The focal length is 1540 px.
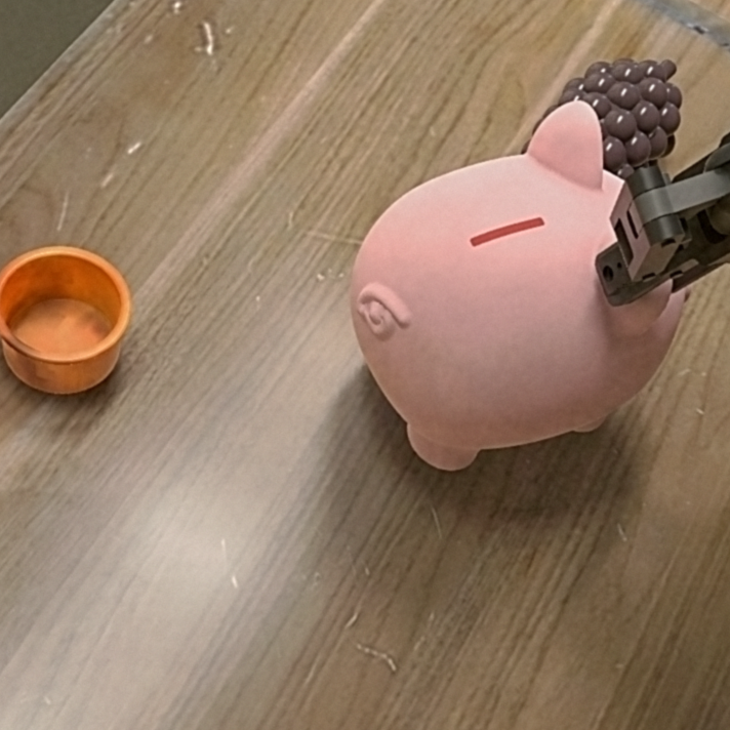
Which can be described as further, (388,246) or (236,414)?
(236,414)

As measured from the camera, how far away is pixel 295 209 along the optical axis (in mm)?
776

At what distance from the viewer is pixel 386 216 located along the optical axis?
64.8cm

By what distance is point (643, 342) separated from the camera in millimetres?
631

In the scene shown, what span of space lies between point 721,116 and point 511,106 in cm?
12.2

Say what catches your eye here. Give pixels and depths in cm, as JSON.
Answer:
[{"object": "orange cup", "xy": [51, 340], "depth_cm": 71.0}, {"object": "pink piggy bank", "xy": [491, 322], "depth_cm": 60.7}]

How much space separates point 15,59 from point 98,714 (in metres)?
1.410

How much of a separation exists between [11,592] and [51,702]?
5.2 cm

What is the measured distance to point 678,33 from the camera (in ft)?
2.901

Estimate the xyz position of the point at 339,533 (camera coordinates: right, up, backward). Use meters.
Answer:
(-0.011, -0.076, -0.688)

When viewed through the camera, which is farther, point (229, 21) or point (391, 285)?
point (229, 21)

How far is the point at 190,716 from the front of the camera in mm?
634

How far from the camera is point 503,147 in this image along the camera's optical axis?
819 mm

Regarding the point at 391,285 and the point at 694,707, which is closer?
the point at 391,285

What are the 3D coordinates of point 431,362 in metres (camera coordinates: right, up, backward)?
(0.027, 0.001, -0.618)

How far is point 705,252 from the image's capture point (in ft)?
1.765

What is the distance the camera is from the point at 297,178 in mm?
786

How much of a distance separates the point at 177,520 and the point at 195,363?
0.265 feet
